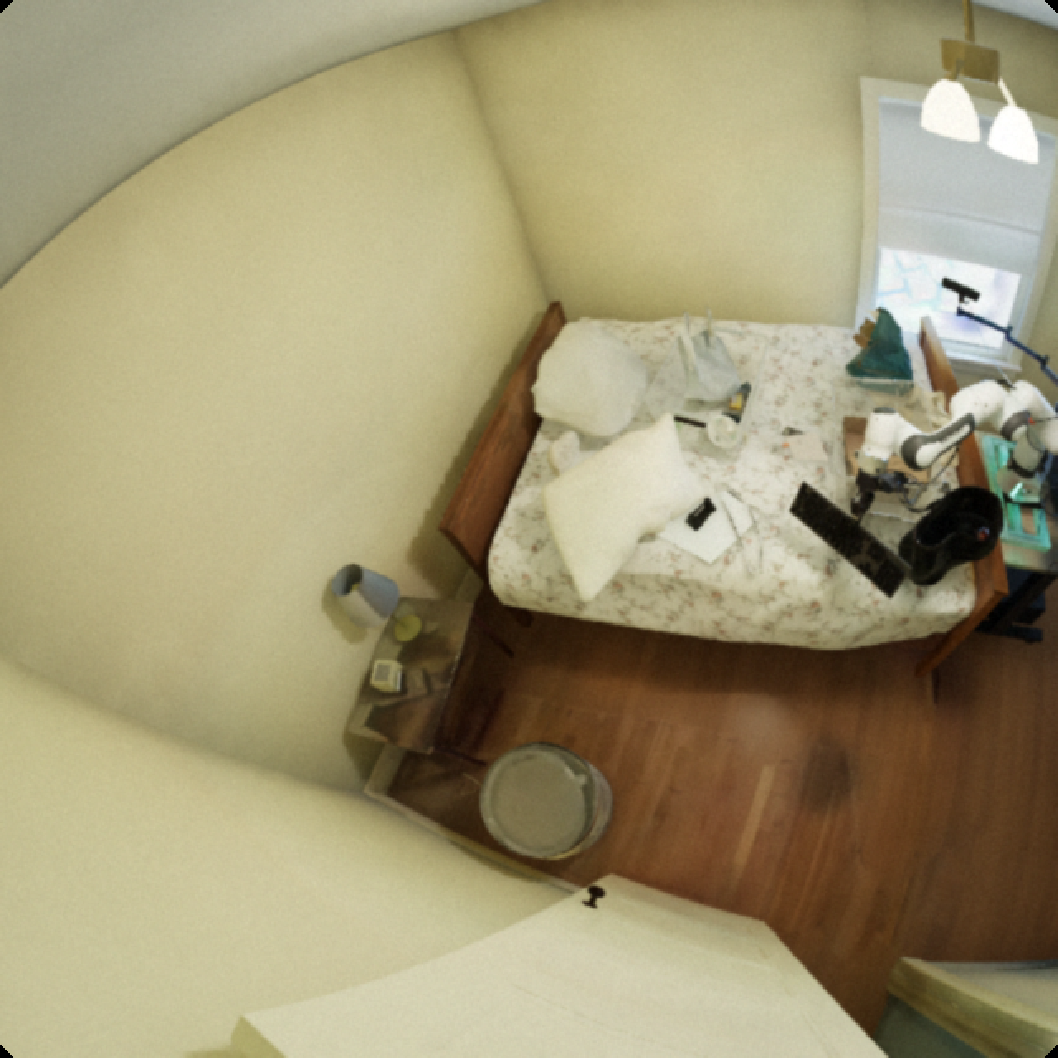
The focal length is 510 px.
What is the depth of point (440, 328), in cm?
211.3
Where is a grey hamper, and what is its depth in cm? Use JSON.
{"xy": [554, 781], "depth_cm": 169.2}
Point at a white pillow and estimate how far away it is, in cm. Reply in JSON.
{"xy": [599, 364], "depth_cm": 214.5}
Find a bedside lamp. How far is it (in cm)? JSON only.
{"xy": [377, 592], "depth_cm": 176.4}
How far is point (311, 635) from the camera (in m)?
1.759
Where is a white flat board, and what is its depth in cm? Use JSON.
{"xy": [691, 539], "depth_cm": 173.1}
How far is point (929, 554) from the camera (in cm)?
115.9
